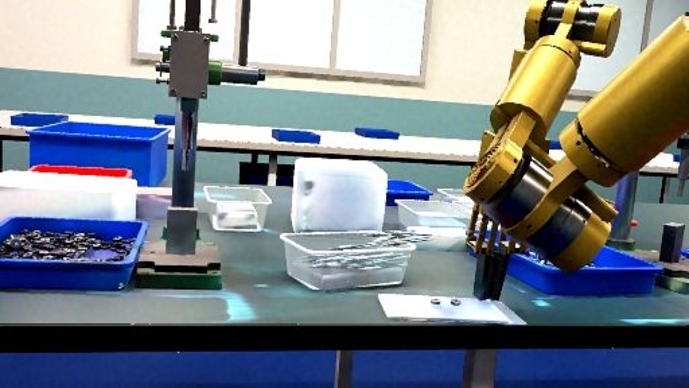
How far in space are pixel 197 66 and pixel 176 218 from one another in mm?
223

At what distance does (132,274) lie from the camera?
1.078 metres

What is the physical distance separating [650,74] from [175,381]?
220.5cm

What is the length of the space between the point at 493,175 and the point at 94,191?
2.629 ft

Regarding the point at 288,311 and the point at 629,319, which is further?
the point at 629,319

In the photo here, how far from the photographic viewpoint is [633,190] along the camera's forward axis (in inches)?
54.02

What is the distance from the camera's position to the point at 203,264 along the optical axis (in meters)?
1.031

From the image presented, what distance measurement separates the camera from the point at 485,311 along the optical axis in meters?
1.007

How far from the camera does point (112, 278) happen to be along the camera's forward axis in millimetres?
980

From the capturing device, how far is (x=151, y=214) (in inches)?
58.65

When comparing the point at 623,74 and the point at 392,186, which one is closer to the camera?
the point at 623,74

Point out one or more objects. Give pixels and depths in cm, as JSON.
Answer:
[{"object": "small translucent tub", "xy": [224, 206], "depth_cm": 141.1}, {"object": "white sheet", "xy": [485, 309], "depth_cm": 101.9}]

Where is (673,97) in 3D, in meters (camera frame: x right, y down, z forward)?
(0.288, -0.084, 0.636)

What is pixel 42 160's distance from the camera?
1.699m

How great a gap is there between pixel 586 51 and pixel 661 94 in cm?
25.0

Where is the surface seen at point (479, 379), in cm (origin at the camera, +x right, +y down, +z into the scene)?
(21.5, 29.4, 115.4)

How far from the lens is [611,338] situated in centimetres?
101.8
